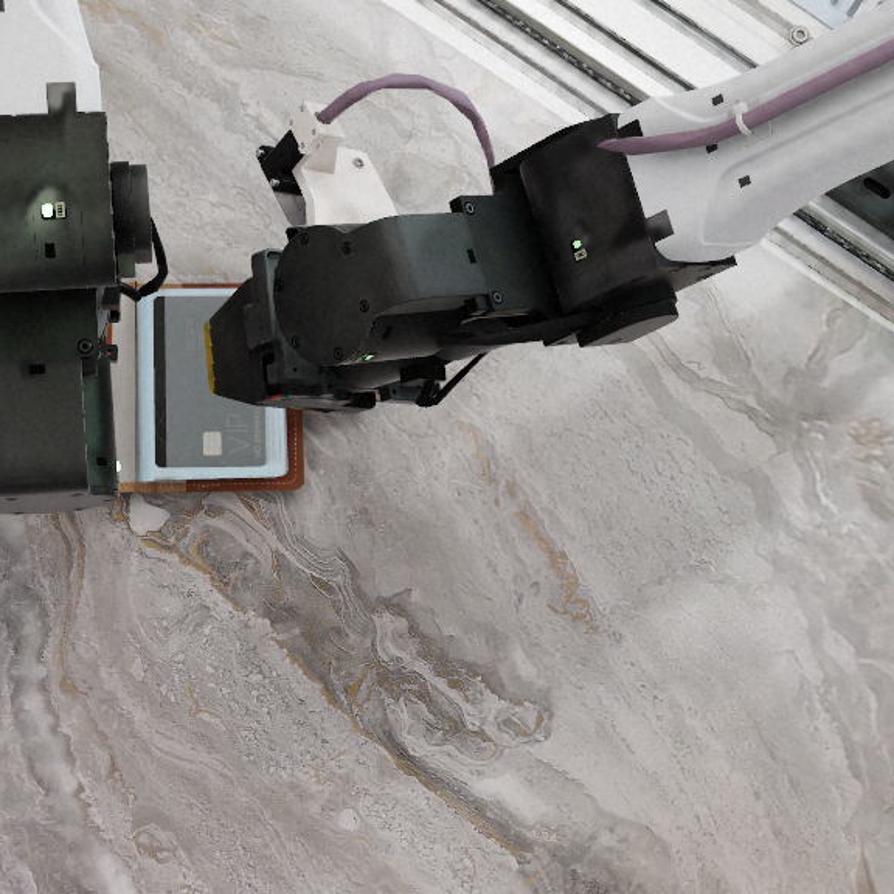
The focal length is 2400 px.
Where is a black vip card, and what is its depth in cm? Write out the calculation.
Location: (157, 388)
Opposite edges: (159, 296), (159, 467)
Size in pixels = 467 - 296 = 171 px
Real size ~ 8.5 cm
Depth = focal length * real size / size in pixels = 2400 * 8.5 / 171 = 119.3 cm
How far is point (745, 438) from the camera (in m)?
1.221
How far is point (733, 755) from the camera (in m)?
1.191
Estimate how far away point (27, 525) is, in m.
1.165
